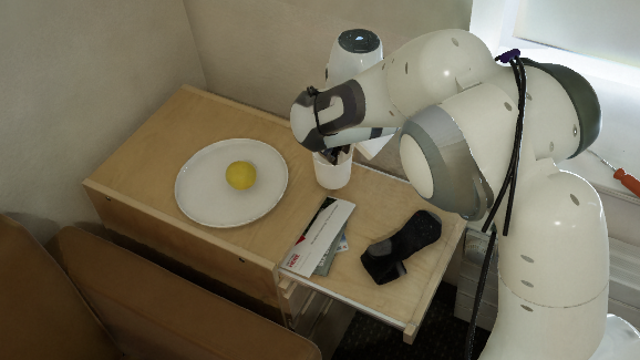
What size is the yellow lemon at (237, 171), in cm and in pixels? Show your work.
Actual size ≈ 7.1 cm
Edge pixels: (230, 164), (251, 185)
Size in pixels = √((251 - 230)² + (185 - 164)²) = 30 px
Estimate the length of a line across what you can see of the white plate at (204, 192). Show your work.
Actual size ≈ 27.1 cm
Edge pixels: (174, 183), (287, 183)
Size in pixels = 287 - 174 = 113 px
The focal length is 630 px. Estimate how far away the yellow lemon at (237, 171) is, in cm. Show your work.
Depth = focal length × actual size / size in pixels = 630 × 7.1 / 30 = 149.1 cm
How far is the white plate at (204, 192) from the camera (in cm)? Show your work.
Depth = focal length × actual size / size in pixels = 630 × 27.1 / 113 = 151.1 cm
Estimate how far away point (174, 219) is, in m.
1.437
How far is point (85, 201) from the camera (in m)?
1.601
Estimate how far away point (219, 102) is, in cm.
171.7
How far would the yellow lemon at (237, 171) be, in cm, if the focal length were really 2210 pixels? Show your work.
Depth = focal length × actual size / size in pixels = 2210 × 7.1 / 30 = 523.0 cm
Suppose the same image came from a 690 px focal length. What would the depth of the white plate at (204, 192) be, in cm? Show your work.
Depth = focal length × actual size / size in pixels = 690 × 27.1 / 113 = 165.5 cm
